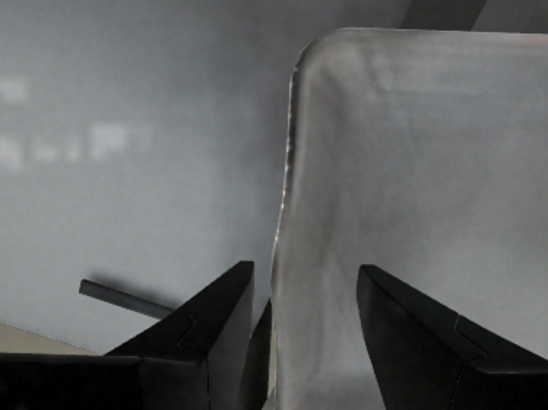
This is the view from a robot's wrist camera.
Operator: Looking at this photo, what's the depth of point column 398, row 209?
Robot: 0.113m or so.
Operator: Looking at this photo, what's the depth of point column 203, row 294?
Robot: 0.080m or so.
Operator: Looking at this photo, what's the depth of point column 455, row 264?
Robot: 0.118m or so.
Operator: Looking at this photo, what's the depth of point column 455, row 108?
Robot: 0.101m or so.
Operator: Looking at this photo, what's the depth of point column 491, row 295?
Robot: 0.122m or so.
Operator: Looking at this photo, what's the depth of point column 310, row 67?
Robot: 0.090m or so.
